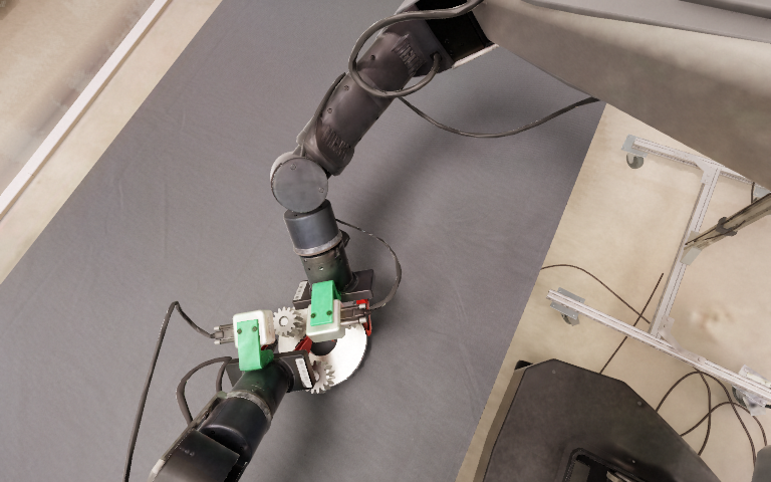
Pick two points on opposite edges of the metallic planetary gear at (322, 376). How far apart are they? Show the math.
Real span ≈ 4.2 cm
Opposite edges: (319, 393), (325, 361)
Span in the image = √((325 - 319)² + (393 - 361)²) = 33 px
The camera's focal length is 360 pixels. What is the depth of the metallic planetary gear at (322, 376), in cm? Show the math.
Depth = focal length × real span / span in the image = 360 × 4.2 / 33 = 45.8 cm
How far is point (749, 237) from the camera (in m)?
1.317
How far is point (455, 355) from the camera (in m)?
0.515
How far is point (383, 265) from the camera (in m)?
0.580
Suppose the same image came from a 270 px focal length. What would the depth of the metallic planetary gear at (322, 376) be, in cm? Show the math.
Depth = focal length × real span / span in the image = 270 × 4.2 / 33 = 34.4 cm
